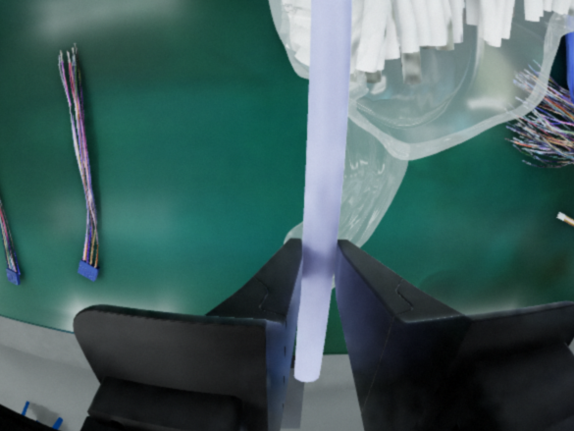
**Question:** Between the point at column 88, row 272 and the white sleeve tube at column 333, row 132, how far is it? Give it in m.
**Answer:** 0.289

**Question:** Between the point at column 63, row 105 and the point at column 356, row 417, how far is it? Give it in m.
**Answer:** 1.896

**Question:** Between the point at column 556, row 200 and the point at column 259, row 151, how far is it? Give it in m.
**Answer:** 0.307

